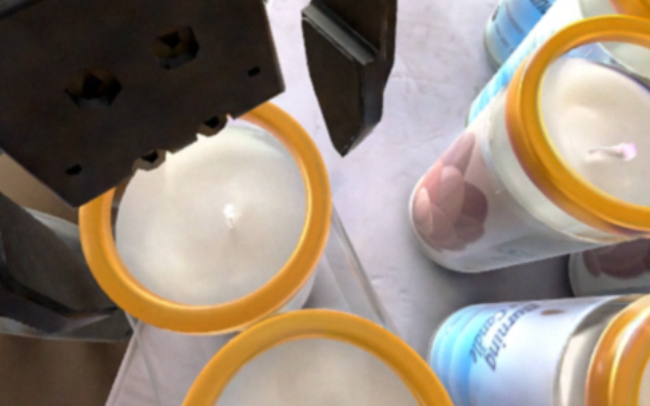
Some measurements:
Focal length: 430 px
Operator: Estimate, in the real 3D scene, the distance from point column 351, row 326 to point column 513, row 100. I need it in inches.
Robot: 3.3 in.
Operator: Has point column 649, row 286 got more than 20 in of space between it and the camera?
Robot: No.
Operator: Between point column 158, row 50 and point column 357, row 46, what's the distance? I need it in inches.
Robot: 2.4 in.
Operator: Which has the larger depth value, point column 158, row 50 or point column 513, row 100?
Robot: Point column 513, row 100.
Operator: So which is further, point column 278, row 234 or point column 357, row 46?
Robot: Point column 278, row 234.
